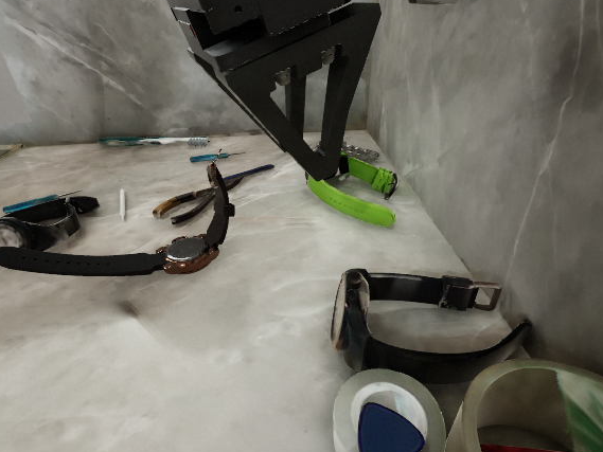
line length the black watch near <351, 284> to pixel <197, 433> ... 11.2 cm
sensor-to-black watch near <351, 284> distance ... 19.4 cm
pixel <315, 197> depth ... 39.4 cm
depth gap the tape roll near <388, 383> vs pixel <252, 43> ... 5.5 cm
more distant of pixel <197, 433> / pixel <29, 232> ... pixel <29, 232>
pixel <375, 180> camera depth ... 39.9 cm
